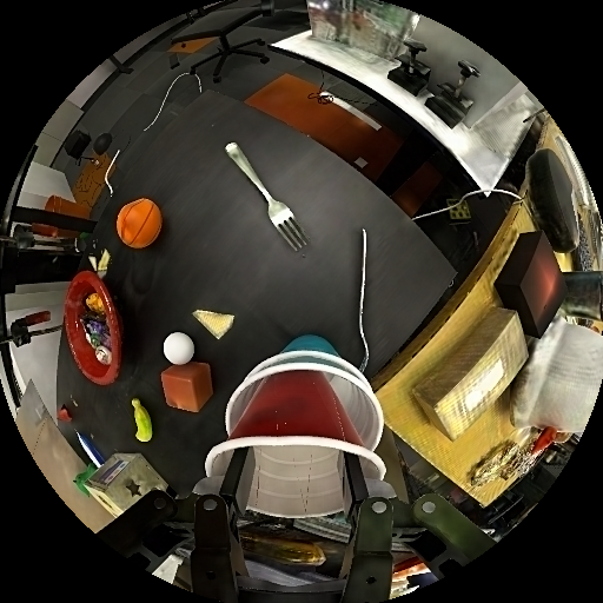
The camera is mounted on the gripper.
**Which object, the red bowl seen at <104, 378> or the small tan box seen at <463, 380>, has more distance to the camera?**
The red bowl

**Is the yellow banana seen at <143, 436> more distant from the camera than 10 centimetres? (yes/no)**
Yes

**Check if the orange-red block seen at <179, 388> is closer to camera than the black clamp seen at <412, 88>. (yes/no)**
Yes

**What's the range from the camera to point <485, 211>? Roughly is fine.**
~88 centimetres

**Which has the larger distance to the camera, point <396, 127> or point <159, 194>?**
Point <396, 127>

